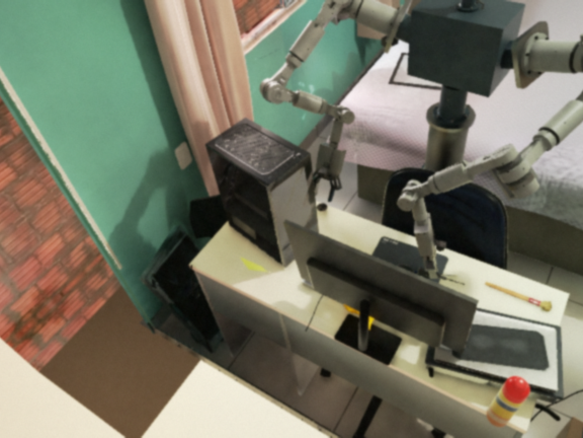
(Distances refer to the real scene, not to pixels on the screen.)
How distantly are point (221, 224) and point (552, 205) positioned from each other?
4.712 feet

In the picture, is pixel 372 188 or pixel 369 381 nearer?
pixel 369 381

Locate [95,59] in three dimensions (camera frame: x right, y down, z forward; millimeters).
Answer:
(-674, -548, 1694)

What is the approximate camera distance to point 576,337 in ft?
7.35

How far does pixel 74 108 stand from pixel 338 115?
907 millimetres

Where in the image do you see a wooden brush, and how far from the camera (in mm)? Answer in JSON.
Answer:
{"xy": [548, 304], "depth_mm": 1533}

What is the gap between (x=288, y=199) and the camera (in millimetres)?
1554

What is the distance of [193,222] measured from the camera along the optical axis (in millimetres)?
2376

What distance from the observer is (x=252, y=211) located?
5.948 feet

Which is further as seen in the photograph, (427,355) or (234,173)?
(234,173)

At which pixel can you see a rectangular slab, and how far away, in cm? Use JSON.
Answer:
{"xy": [550, 382], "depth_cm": 130.5}

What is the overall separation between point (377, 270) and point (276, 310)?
51.3 centimetres

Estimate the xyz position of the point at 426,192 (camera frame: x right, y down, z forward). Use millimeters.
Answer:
(372, -74, 1353)

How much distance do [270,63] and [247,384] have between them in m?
1.63

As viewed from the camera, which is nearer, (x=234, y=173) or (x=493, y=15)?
(x=493, y=15)

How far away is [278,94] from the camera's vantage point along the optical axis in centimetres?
152.3

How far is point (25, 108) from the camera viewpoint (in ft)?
5.04

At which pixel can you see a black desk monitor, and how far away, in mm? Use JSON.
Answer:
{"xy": [383, 289], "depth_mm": 1326}

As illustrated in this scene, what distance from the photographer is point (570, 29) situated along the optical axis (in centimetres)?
268.6

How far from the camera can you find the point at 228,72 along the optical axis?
213.9 centimetres

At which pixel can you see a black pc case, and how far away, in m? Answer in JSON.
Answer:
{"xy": [283, 176], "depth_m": 1.478}
